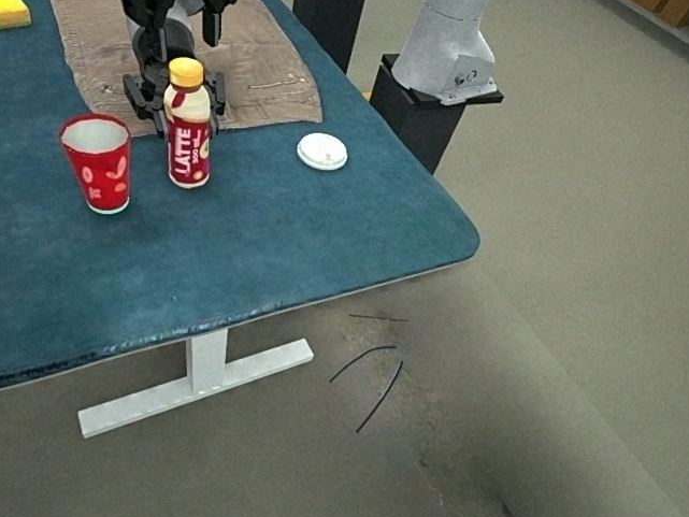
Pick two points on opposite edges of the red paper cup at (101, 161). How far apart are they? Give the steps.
True size ≈ 7.1 cm
Edge pixels: (75, 173), (128, 150)
Size in the image = sqrt((128 - 75)^2 + (173 - 150)^2) = 58 px
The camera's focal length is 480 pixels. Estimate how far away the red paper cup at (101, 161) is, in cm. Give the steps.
Distance from the camera = focal length * true size / size in the image = 480 * 7.1 / 58 = 58.8 cm
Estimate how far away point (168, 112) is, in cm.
60.1
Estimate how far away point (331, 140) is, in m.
0.801
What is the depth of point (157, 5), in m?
0.490
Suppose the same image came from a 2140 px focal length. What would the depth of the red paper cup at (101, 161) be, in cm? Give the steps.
Distance from the camera = focal length * true size / size in the image = 2140 * 7.1 / 58 = 262.0 cm
